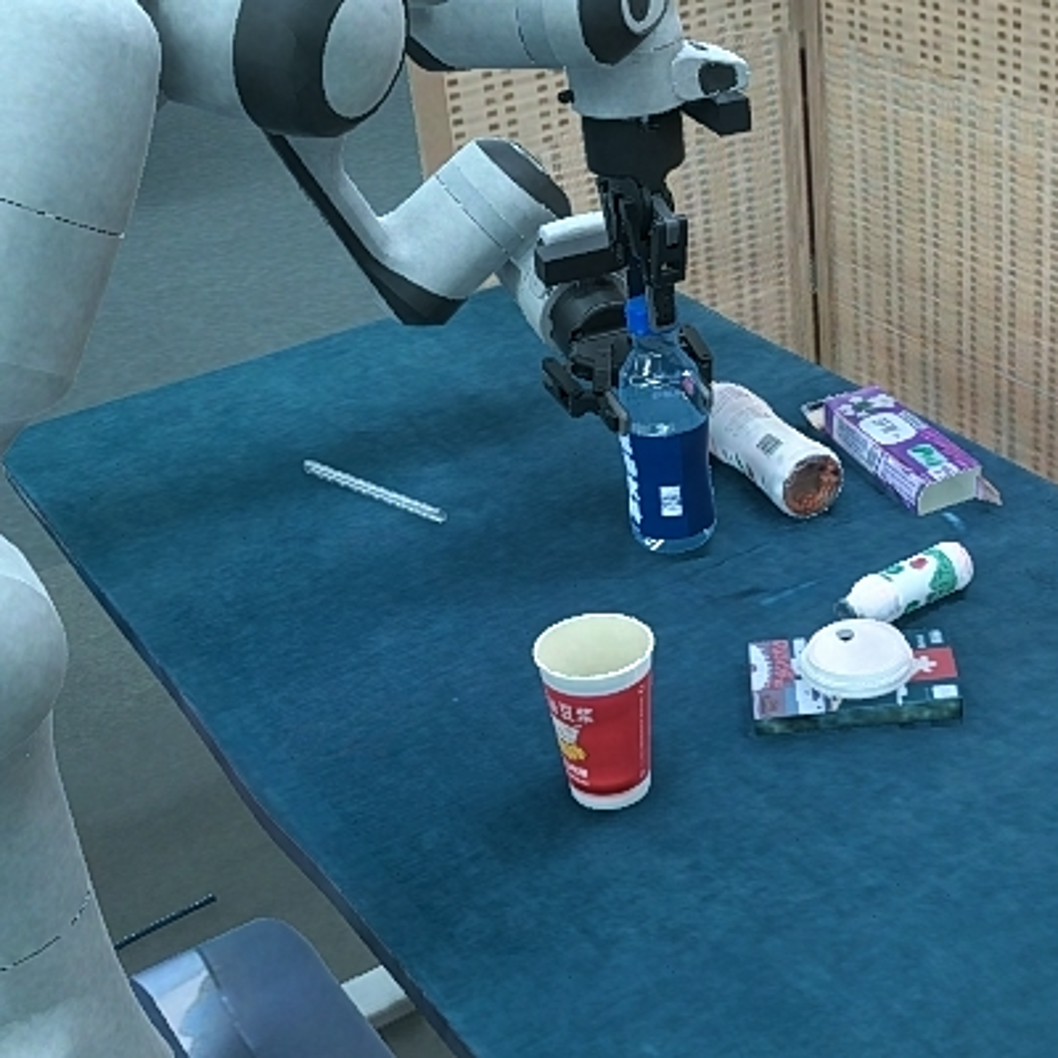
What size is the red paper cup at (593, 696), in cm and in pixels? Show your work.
Physical span ≈ 13.1 cm
Edges: (593, 613), (593, 808)
Span in the image = 808 − 613 = 195 px
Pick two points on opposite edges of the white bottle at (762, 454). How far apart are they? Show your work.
Physical span ≈ 5.6 cm
Edges: (747, 475), (786, 423)
Span in the image = √((786 − 747)² + (475 − 423)²) = 65 px
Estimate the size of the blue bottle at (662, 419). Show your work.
Physical span ≈ 18.3 cm
Edges: (656, 336), (673, 552)
Span in the image = √((673 − 656)² + (552 − 336)²) = 217 px
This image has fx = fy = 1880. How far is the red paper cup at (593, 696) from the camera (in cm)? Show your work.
Depth = focal length × physical span ÷ span in the image = 1880 × 13.1 ÷ 195 = 126.3 cm
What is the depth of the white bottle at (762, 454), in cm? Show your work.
Depth = focal length × physical span ÷ span in the image = 1880 × 5.6 ÷ 65 = 162.0 cm
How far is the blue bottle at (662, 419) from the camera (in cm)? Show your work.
Depth = focal length × physical span ÷ span in the image = 1880 × 18.3 ÷ 217 = 158.5 cm
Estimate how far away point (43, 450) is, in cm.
181.7
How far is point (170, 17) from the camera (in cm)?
87.1
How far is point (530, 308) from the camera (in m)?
1.624
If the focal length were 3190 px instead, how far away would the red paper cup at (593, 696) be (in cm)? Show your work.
Depth = focal length × physical span ÷ span in the image = 3190 × 13.1 ÷ 195 = 214.3 cm
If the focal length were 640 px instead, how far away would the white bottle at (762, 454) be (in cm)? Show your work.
Depth = focal length × physical span ÷ span in the image = 640 × 5.6 ÷ 65 = 55.1 cm
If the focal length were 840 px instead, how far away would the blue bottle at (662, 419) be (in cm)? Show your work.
Depth = focal length × physical span ÷ span in the image = 840 × 18.3 ÷ 217 = 70.8 cm
